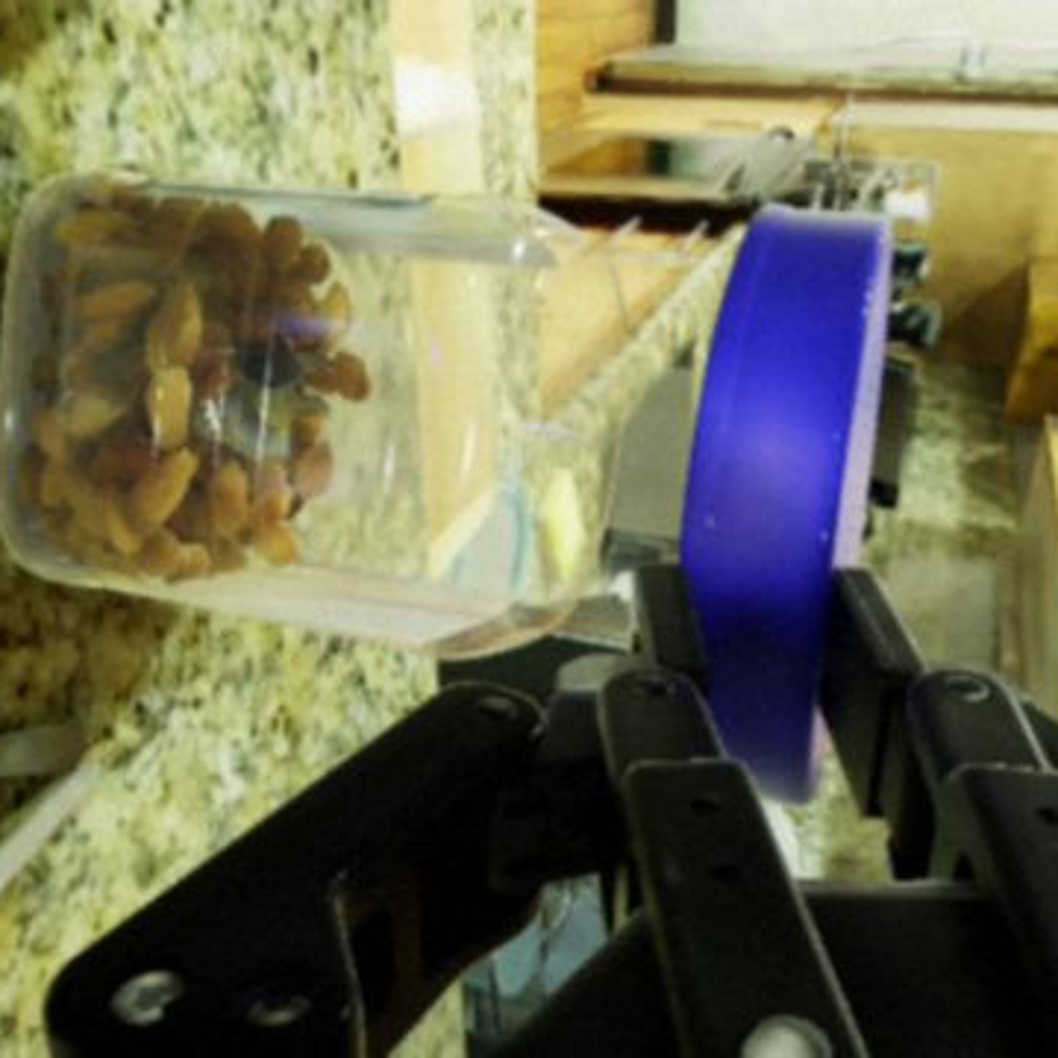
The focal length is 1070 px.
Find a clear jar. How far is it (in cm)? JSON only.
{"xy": [163, 371], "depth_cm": 26.2}
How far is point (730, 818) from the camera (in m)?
0.09
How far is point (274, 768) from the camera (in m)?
0.45
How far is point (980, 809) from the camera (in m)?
0.10
